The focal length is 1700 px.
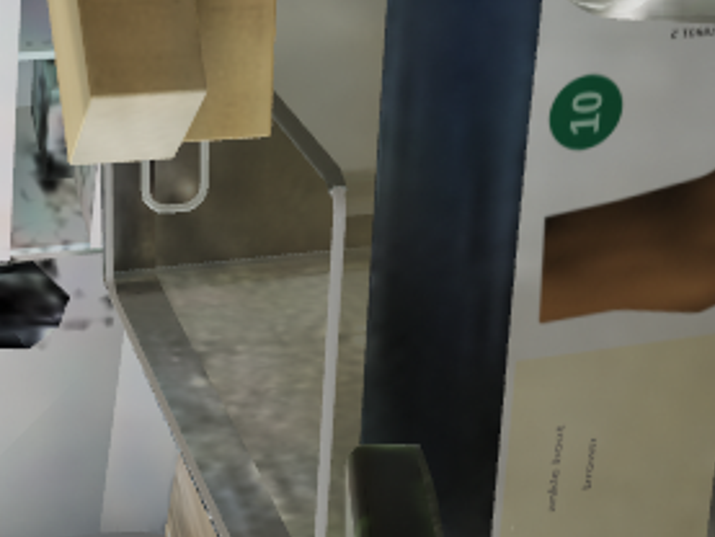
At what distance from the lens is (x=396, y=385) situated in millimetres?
382

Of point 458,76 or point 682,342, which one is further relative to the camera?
point 682,342

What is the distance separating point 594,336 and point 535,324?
16 mm

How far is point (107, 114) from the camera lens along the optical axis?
0.207 m

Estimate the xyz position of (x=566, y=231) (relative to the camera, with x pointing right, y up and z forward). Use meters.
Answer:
(0.046, 0.008, 0.379)

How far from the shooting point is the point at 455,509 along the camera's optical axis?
0.402 meters

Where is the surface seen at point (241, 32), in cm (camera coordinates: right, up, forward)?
(-1.5, 3.1, 22.8)

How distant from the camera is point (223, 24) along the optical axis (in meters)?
0.226

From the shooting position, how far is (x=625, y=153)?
1.233ft

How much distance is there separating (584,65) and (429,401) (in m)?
0.082

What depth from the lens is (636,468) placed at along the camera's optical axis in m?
0.415

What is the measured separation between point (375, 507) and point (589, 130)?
9.14 inches

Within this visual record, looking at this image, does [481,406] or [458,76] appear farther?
[481,406]

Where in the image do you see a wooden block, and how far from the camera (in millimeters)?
[148,112], 208 millimeters

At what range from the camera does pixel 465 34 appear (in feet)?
1.156

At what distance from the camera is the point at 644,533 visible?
425 mm

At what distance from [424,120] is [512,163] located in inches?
0.93
